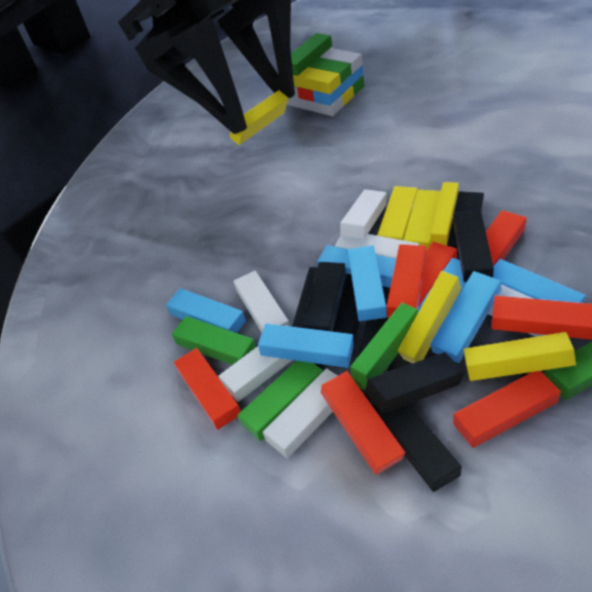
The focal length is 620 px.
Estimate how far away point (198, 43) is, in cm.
38.4
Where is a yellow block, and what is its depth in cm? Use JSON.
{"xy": [280, 100], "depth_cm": 45.8}
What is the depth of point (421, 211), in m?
0.413
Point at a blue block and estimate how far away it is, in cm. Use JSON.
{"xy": [466, 322], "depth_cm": 34.0}
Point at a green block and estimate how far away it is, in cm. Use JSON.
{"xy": [215, 339], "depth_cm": 37.5}
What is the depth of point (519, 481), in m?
0.293
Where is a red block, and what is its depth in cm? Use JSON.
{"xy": [336, 394], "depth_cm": 32.1}
